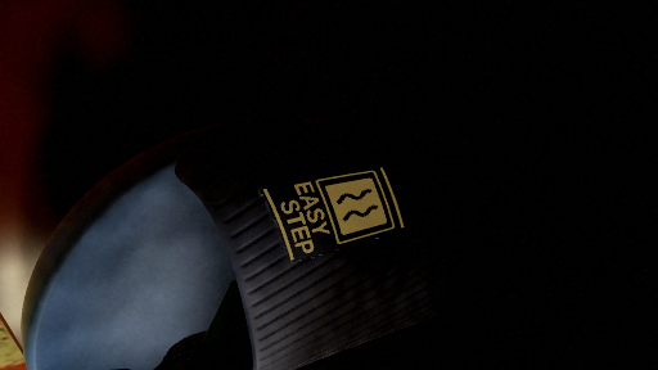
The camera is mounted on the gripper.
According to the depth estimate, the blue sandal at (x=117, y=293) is 13.4 cm from the camera.
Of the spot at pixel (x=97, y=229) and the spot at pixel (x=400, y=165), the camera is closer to the spot at pixel (x=97, y=229).
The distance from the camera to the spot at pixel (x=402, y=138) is 14.7 cm.
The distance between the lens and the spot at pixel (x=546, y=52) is 34.9 cm.
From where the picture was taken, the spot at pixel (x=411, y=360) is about 19.4 cm away.
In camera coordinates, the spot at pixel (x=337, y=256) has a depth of 13.4 cm.
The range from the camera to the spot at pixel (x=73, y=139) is 14.1 cm.
